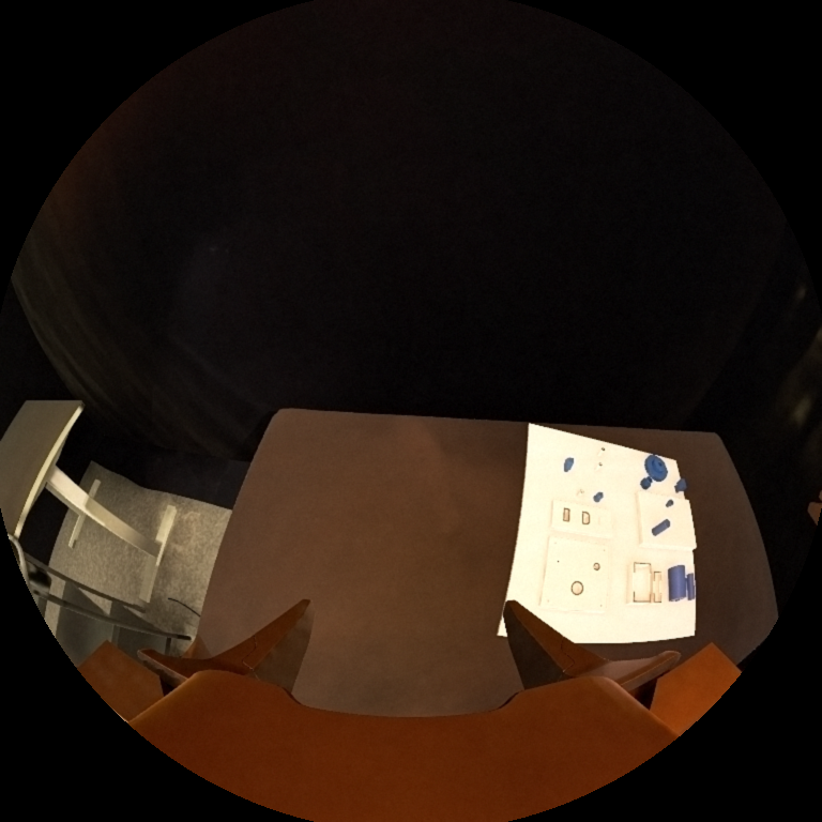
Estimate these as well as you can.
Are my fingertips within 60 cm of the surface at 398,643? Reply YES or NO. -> YES
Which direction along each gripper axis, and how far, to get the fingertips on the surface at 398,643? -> 1.5 cm to the left, then 22.8 cm down, then 15.7 cm forward
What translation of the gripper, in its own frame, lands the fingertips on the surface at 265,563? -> 21.5 cm to the left, then 16.5 cm down, then 23.1 cm forward
